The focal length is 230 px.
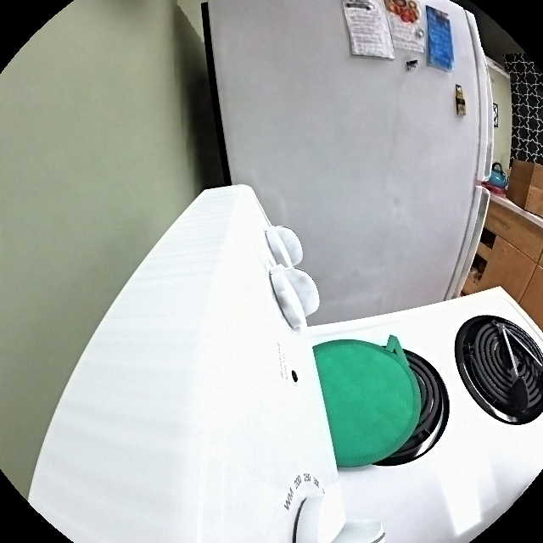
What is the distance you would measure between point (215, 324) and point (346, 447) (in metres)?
0.24

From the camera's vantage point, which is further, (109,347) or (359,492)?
(359,492)

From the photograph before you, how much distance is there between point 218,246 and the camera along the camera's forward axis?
118 millimetres

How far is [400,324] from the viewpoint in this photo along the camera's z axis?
360 millimetres

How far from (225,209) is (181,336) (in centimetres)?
12.6

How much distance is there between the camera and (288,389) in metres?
0.10

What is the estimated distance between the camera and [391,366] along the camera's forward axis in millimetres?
274

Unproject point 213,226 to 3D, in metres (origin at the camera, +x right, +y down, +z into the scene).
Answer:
(-0.038, -0.029, 0.144)

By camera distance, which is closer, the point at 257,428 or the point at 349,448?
the point at 257,428

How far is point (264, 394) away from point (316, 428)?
67 mm

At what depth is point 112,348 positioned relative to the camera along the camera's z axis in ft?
0.20

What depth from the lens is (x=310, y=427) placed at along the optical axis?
105 millimetres

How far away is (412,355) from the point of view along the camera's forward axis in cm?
29.6

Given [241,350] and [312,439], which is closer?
[241,350]

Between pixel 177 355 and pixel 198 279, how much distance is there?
0.04 m

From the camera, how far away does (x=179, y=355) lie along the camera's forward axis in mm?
60

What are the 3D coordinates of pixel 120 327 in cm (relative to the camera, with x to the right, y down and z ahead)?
(-5.5, 2.1, 7.0)
